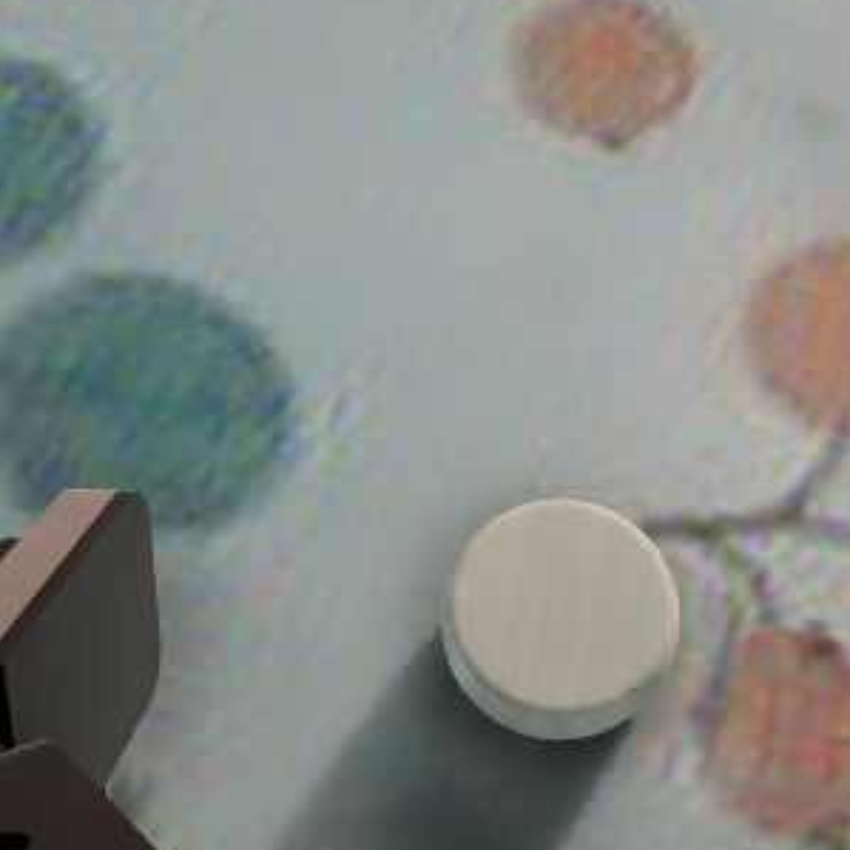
**To get my fingers lined up with the spot at (46, 154), which way and how far do I move sideways in meters?**
0.065 to the left

**Find the gripper displacement, left-right and up-down in the camera view, that aligns it with the spot at (578, 58). [meters]**
0.001 to the left; 0.045 up

**Estimate the left/right move needed to align the gripper with the spot at (106, 197). [meters]**
0.058 to the left

